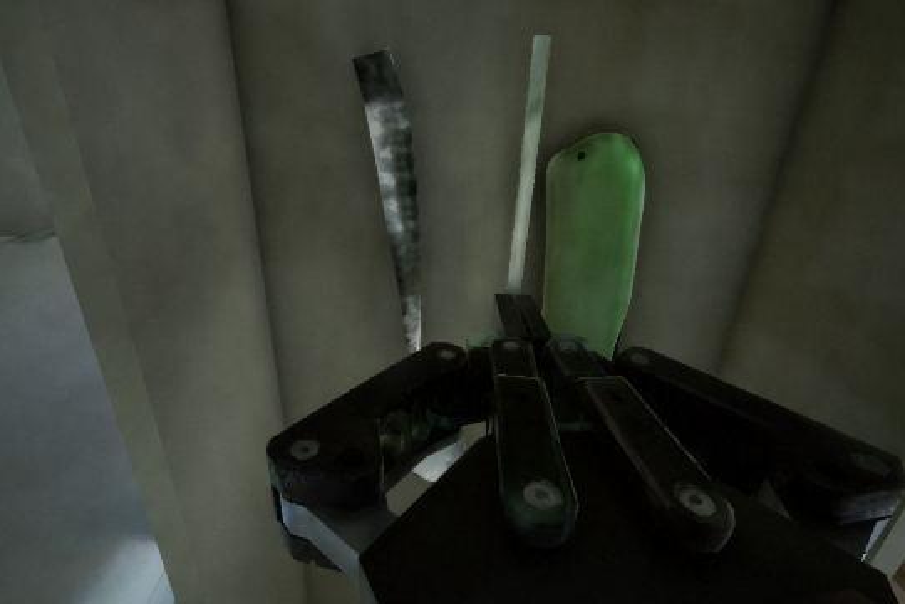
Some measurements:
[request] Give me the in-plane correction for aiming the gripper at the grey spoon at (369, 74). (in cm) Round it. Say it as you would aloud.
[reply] left five centimetres and up nine centimetres
